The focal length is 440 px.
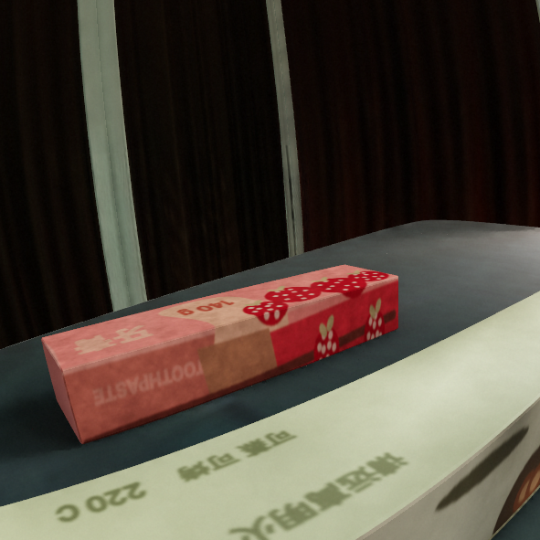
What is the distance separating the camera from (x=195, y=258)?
828 millimetres

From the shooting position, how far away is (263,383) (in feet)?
0.639

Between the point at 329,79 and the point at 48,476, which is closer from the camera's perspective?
the point at 48,476

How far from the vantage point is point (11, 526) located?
0.059 m

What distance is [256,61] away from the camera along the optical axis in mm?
971

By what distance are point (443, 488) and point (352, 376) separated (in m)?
0.125

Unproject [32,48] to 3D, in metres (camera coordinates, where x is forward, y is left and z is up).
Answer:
(0.526, 0.334, 0.332)

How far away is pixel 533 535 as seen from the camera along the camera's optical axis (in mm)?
89

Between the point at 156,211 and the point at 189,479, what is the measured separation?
27.35 inches

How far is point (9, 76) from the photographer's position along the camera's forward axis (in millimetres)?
505

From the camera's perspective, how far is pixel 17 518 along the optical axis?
62mm

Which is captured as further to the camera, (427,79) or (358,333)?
(427,79)

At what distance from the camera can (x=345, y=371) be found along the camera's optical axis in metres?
0.200

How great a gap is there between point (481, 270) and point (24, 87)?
614mm

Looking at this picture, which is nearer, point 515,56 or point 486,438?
point 486,438

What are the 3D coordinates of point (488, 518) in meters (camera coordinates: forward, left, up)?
(0.086, -0.054, -0.057)

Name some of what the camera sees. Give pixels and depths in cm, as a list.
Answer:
- long pink box (108,385): 15.5 cm

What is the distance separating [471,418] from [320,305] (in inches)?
4.90
